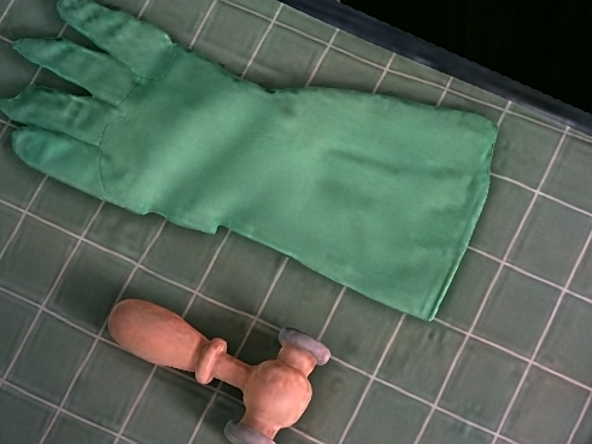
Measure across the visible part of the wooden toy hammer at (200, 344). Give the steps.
Real span ≈ 12.2 cm
Edge pixels: (128, 299), (304, 410)
Apparent span = √((304 − 128)² + (410 − 299)²) = 208 px
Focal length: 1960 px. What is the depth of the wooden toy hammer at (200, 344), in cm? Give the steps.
Distance from the camera = focal length × real span / apparent span = 1960 × 12.2 / 208 = 115.0 cm
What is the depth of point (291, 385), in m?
1.10
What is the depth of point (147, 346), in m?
1.12
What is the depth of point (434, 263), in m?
1.15
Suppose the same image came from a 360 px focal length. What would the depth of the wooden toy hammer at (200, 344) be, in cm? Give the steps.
Distance from the camera = focal length × real span / apparent span = 360 × 12.2 / 208 = 21.1 cm
